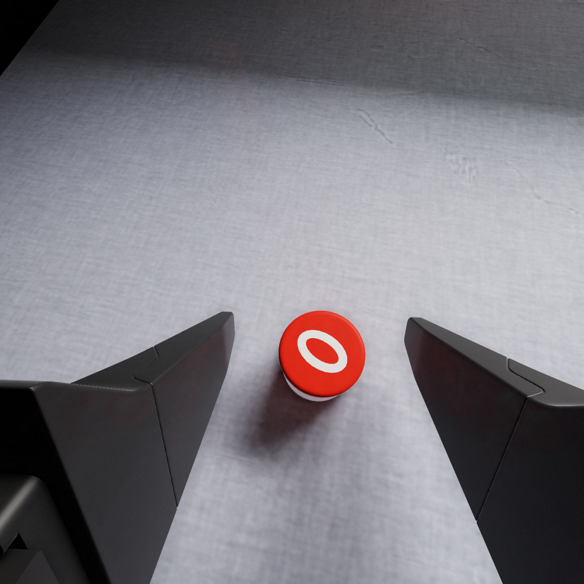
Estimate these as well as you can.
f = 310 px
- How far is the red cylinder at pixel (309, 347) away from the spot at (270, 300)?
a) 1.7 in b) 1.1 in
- a
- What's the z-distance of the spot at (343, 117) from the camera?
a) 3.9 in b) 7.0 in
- b
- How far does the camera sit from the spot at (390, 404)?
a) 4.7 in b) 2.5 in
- a
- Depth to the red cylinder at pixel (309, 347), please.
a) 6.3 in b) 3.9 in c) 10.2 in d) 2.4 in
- b
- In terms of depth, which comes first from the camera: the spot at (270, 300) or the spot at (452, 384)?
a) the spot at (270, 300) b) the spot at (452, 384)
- b
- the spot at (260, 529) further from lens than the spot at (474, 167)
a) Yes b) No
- b
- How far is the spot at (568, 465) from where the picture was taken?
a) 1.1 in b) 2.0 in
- b
